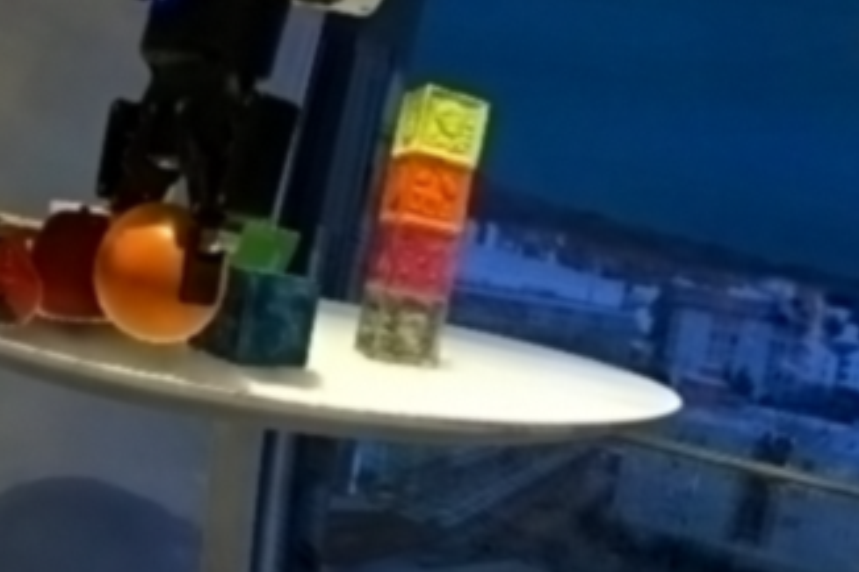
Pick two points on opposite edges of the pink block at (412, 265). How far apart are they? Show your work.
True size ≈ 5.0 cm
Opposite edges: (407, 292), (420, 226)
Apparent size = √((420 - 407)² + (292 - 226)²) = 67 px
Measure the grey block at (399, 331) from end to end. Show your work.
True size ≈ 5.5 cm
Opposite edges: (394, 363), (406, 292)
Apparent size = √((406 - 394)² + (363 - 292)²) = 72 px
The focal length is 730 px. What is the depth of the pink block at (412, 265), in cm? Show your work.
Distance from the camera = focal length · true size / apparent size = 730 · 5.0 / 67 = 54.5 cm
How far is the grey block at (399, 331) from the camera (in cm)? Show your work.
Distance from the camera = focal length · true size / apparent size = 730 · 5.5 / 72 = 55.8 cm
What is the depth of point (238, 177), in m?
0.304
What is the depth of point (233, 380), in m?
0.348
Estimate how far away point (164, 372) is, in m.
0.326
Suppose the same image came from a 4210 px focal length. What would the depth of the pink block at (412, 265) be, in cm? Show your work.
Distance from the camera = focal length · true size / apparent size = 4210 · 5.0 / 67 = 314.2 cm
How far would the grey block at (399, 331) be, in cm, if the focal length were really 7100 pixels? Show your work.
Distance from the camera = focal length · true size / apparent size = 7100 · 5.5 / 72 = 542.4 cm
